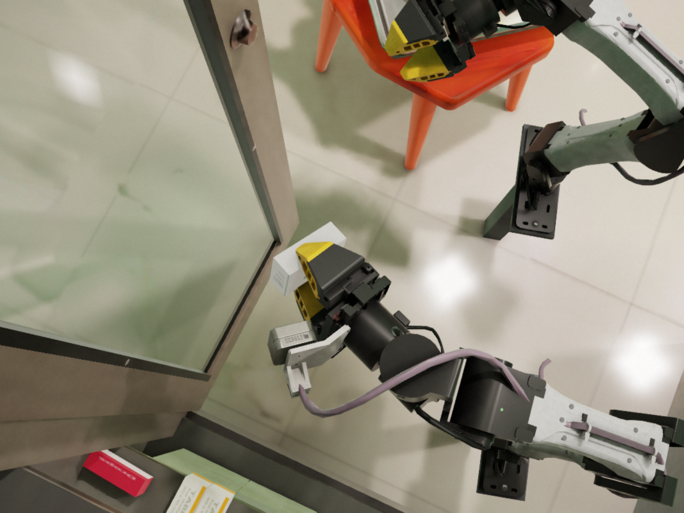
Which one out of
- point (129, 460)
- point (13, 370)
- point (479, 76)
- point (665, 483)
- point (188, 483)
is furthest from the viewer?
point (479, 76)

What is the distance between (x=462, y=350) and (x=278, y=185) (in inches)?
22.98

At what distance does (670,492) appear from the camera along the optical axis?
2.398ft

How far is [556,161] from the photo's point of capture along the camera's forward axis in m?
1.13

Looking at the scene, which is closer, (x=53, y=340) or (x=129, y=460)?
(x=53, y=340)

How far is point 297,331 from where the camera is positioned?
68.7 cm

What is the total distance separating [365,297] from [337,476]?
0.90 metres

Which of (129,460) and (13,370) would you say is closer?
(13,370)

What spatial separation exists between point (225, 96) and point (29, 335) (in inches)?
12.63

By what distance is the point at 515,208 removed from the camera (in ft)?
4.19

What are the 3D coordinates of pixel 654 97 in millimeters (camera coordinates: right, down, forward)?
(386, -196, 862)

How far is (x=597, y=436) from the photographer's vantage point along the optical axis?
0.71 m

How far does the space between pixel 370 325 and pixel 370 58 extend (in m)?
0.76

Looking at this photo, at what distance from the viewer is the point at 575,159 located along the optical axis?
43.26 inches

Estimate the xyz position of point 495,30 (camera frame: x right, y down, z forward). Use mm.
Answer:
(198, -292, 908)

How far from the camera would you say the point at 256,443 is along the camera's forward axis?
1410mm

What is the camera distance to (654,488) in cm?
73.8

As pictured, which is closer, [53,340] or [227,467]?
[53,340]

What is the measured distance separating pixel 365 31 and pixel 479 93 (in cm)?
24.8

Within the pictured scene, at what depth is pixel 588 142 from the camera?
1.04 m

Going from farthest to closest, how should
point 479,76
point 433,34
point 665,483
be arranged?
point 479,76
point 433,34
point 665,483

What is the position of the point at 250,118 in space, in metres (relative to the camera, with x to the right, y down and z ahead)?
(-0.105, -0.160, 0.823)

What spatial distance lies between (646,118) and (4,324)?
2.733 ft
